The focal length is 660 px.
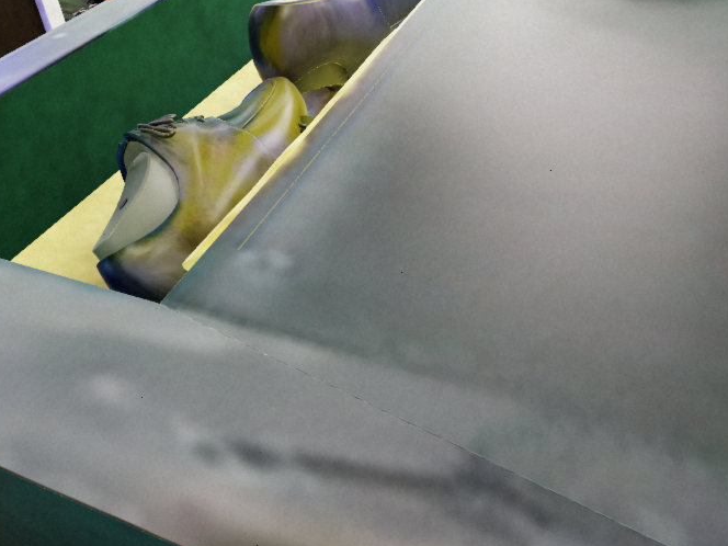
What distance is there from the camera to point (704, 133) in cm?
40.6

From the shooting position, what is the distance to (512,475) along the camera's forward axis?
0.805ft

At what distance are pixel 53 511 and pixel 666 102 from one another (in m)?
0.420

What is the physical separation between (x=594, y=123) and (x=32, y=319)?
0.342 metres

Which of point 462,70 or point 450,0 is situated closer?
point 462,70

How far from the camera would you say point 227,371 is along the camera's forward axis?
28.4 cm

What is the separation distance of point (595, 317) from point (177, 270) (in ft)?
0.850

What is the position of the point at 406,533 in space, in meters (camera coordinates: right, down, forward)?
(0.014, 0.088, 0.232)

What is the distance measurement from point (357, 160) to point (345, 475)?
206mm

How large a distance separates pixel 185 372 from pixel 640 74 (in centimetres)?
37.8

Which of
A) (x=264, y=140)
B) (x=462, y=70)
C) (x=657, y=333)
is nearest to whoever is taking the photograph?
(x=657, y=333)

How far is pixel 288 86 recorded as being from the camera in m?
0.580

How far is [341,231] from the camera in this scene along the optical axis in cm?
34.9

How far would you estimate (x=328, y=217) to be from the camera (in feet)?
1.173

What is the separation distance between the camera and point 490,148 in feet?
1.318

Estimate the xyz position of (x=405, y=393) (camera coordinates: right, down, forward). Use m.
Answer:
(0.017, 0.048, 0.273)

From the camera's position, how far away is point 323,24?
0.594 metres

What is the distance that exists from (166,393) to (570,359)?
6.66 inches

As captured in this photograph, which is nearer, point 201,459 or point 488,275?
point 201,459

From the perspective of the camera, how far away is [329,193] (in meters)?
0.374

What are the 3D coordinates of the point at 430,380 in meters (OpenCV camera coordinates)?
(0.027, 0.044, 0.277)

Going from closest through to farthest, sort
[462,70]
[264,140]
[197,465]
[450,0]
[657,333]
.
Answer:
[197,465] < [657,333] < [462,70] < [264,140] < [450,0]

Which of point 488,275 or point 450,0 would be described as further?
point 450,0
